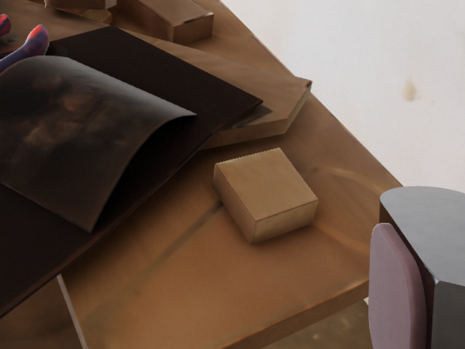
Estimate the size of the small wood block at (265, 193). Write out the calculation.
Actual size ~ 5.2 cm
Edges: (241, 157), (290, 230)
Size in the image = sqrt((290 - 241)**2 + (230 - 157)**2) = 88 px
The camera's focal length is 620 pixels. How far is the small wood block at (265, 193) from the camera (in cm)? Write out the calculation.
Depth = focal length * actual size / size in the image = 620 * 5.2 / 88 = 36.6 cm
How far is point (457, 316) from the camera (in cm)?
9.9
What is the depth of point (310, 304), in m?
0.323
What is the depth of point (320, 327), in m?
1.349
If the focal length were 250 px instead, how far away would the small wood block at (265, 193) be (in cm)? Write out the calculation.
Depth = focal length * actual size / size in the image = 250 * 5.2 / 88 = 14.8 cm
